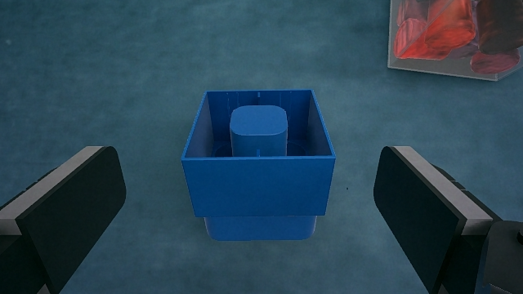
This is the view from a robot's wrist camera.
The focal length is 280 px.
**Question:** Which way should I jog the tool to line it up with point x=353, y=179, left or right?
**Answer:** Right.

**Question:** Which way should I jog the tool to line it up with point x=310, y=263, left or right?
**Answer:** Right.

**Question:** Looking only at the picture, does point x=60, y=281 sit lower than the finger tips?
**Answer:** Yes.

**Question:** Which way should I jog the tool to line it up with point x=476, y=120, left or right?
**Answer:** Right.

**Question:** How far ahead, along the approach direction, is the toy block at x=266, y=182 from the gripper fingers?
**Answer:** 1.5 cm.

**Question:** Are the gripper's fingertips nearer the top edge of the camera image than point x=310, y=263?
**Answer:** Yes.

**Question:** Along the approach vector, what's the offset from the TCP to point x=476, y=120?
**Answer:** 11.1 cm.

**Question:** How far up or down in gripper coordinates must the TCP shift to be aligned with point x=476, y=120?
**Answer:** 2.4 cm down.

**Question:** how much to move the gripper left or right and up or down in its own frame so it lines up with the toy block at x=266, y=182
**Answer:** 0.6 cm to the right; 1.8 cm down.

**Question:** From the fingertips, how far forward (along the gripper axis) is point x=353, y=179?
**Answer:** 8.6 cm.

